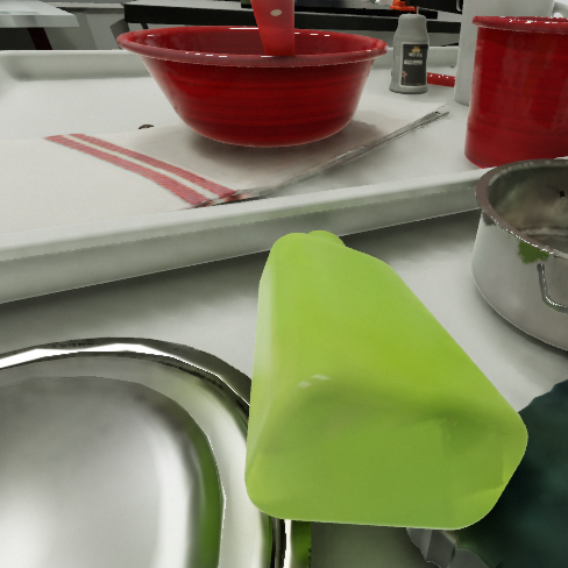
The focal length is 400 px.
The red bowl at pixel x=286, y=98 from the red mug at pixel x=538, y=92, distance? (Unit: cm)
13.7 centimetres.
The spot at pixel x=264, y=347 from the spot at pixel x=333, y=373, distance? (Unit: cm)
2.4 centimetres.
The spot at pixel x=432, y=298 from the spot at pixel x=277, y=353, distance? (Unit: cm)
10.1 centimetres.
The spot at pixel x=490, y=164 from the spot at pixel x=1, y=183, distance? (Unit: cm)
24.4 centimetres.
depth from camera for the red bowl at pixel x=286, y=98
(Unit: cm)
23.0 centimetres.
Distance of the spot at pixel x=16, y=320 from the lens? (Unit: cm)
16.8 centimetres.
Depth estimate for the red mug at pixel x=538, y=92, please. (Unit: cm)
18.4 centimetres.
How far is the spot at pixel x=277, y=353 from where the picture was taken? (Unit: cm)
6.3 centimetres.
